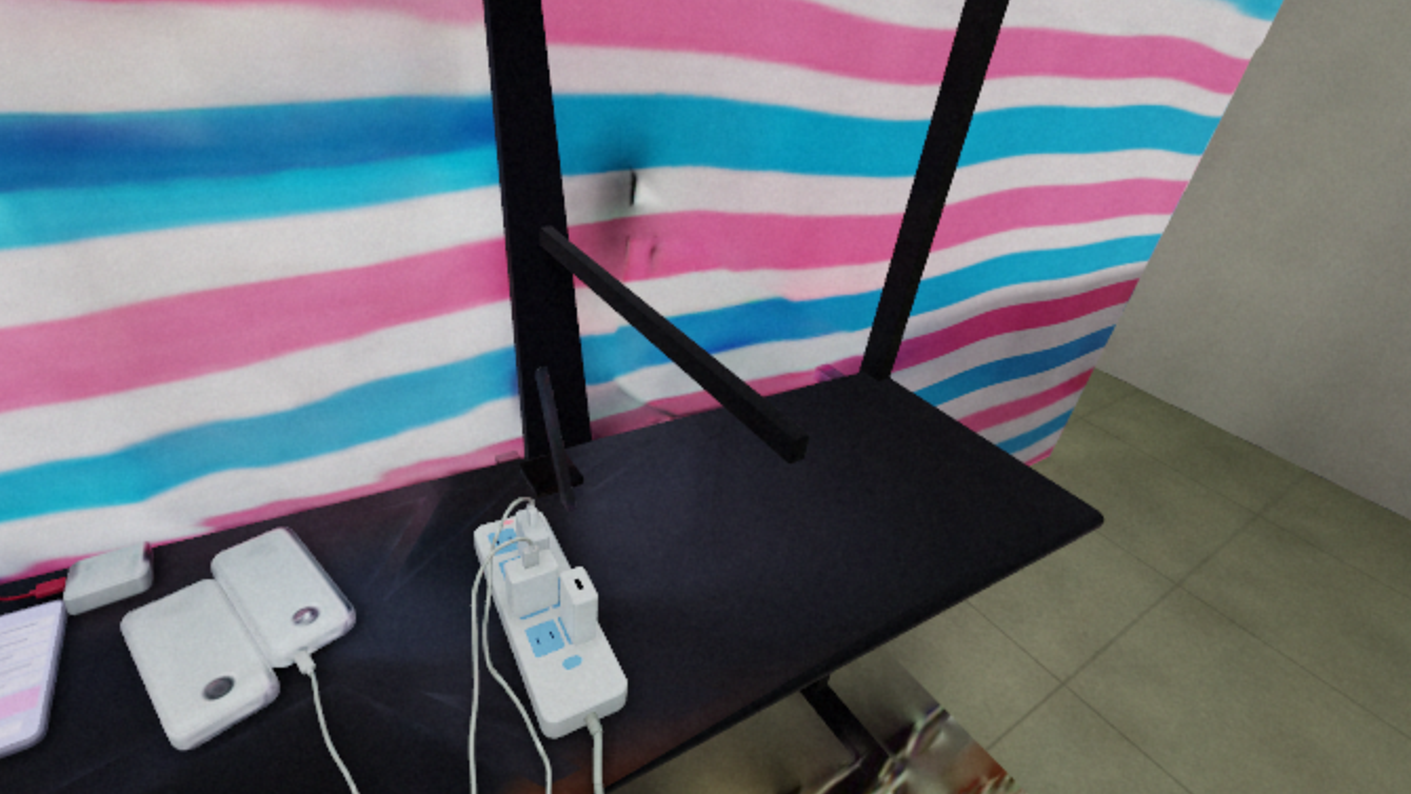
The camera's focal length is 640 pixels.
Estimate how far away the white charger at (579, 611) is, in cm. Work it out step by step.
Physical size ≈ 6.6 cm
Opposite edges: (579, 567), (579, 643)
Apparent size = 643 − 567 = 76 px
Depth = focal length × physical size ÷ apparent size = 640 × 6.6 ÷ 76 = 55.6 cm
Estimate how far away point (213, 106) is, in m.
0.480
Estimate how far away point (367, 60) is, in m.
0.549
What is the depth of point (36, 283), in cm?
45.5
